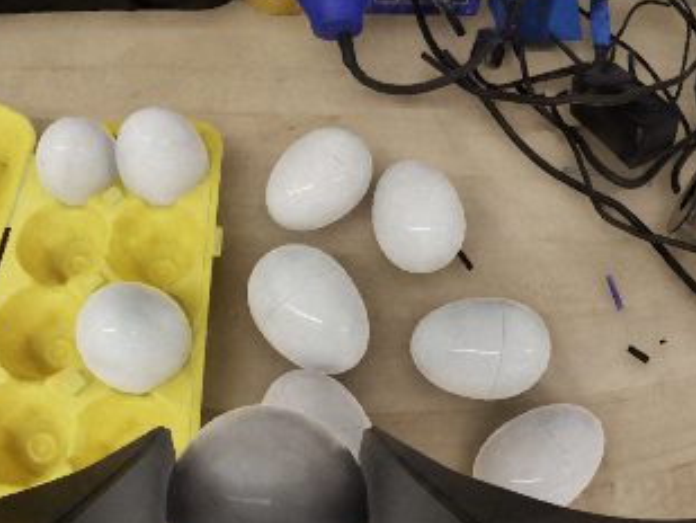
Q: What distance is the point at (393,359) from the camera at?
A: Somewhere near 255 mm.
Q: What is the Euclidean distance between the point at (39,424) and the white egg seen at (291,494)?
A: Around 177 mm.
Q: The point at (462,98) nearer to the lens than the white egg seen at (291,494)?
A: No
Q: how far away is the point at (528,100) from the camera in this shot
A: Roughly 274 mm.
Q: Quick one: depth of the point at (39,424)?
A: Roughly 211 mm from the viewpoint.
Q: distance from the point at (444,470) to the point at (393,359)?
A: Looks like 177 mm.
